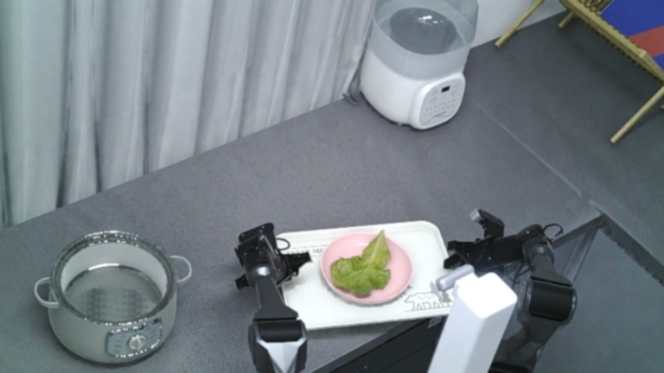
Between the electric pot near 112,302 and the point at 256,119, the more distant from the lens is the point at 256,119.
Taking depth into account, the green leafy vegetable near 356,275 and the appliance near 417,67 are two feet apart.
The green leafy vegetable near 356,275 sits nine feet from the camera.
